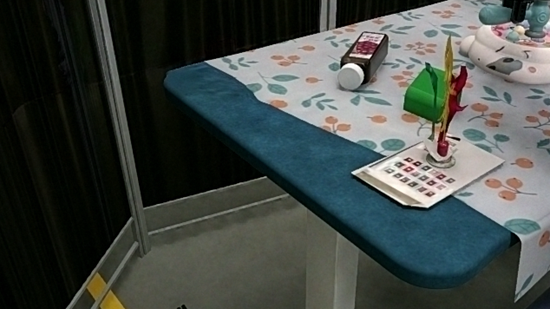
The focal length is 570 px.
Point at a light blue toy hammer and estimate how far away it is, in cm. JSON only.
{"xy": [540, 11], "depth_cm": 95.1}
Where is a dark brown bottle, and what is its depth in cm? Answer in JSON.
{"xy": [363, 54], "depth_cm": 96.3}
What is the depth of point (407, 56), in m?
1.079
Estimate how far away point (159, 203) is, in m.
1.615
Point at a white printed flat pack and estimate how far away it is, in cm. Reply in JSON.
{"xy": [386, 174], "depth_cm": 73.9}
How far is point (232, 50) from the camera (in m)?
1.490
